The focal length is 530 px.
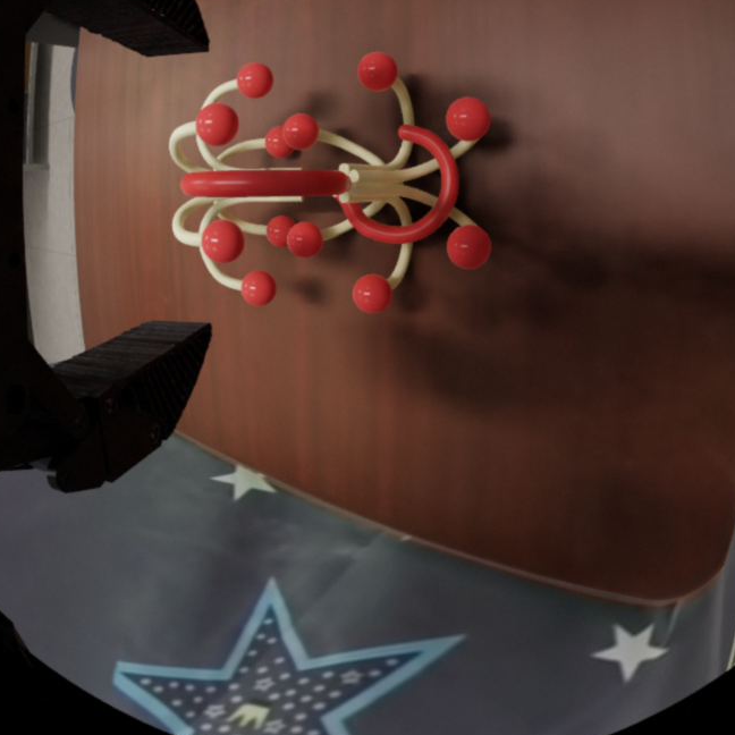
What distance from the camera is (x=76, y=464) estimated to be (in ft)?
0.368

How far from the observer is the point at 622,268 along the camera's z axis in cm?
22.1

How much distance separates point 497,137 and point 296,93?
0.136 m

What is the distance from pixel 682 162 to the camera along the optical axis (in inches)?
7.50

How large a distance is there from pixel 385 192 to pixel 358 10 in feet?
0.397

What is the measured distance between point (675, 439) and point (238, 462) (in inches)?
12.51

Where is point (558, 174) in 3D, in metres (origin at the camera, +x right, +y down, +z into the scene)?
(0.089, -0.086, 0.224)

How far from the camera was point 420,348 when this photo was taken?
0.969 feet

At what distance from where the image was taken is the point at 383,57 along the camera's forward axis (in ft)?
0.704

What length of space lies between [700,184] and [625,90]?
5.4cm

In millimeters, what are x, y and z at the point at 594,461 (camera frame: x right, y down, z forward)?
(114, 53, 256)

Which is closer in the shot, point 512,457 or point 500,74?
point 500,74

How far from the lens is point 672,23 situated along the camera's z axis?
0.557 ft

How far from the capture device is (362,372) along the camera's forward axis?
32.3 centimetres

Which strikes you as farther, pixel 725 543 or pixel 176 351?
pixel 725 543

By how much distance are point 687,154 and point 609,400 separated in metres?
0.121

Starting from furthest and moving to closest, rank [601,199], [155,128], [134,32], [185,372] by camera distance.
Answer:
[155,128] → [601,199] → [185,372] → [134,32]

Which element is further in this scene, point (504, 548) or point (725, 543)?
point (504, 548)

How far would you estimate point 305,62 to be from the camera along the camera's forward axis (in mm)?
283

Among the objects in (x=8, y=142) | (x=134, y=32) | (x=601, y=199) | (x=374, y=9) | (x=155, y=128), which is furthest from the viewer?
(x=155, y=128)

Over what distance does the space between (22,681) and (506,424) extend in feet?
0.919

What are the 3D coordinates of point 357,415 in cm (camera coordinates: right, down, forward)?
(-0.6, 3.0, 33.5)

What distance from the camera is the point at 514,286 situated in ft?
0.832
